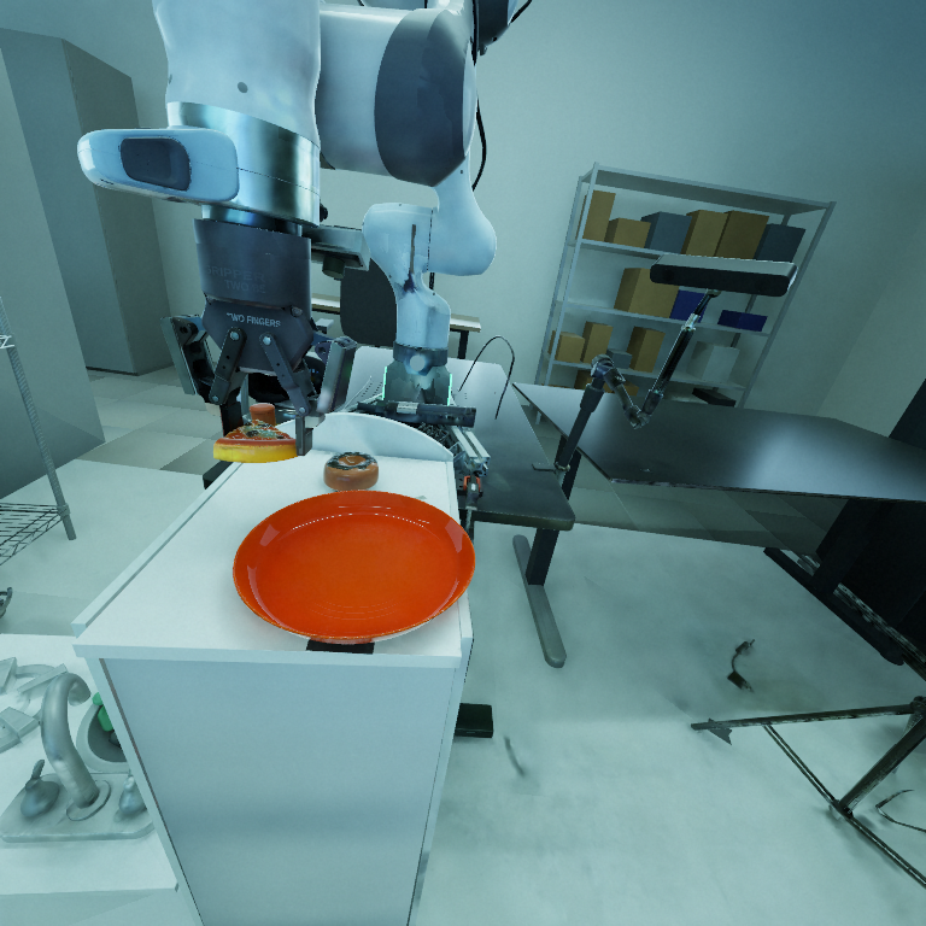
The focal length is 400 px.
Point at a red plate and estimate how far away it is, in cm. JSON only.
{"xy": [305, 555], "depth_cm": 33.1}
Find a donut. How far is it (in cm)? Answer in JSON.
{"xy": [340, 470], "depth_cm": 42.6}
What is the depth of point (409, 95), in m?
0.27
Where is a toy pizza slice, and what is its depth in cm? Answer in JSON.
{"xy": [261, 441], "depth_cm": 32.8}
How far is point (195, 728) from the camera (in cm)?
30.6
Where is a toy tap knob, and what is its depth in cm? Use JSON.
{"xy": [37, 804], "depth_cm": 42.8}
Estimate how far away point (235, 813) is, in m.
0.36
